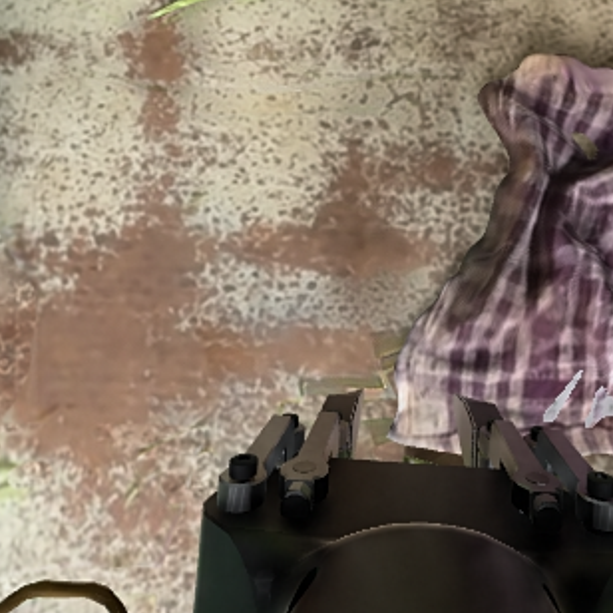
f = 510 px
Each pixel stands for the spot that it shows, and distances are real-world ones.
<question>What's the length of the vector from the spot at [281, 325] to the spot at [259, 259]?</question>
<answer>It comes to 3.2 centimeters.</answer>
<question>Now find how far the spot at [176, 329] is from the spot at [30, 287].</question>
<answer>They're about 7.1 centimeters apart.</answer>
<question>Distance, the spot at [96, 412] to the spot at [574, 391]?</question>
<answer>22.1 centimeters</answer>
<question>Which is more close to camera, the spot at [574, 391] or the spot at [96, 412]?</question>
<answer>Pretty sure it's the spot at [574, 391].</answer>
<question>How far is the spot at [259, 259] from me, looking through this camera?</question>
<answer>The camera is 24.7 centimeters from the spot at [259, 259].</answer>
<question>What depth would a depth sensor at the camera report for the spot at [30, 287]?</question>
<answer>I'd estimate 26.8 centimeters.</answer>
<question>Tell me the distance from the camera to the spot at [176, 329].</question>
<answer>Around 25.9 centimeters.</answer>
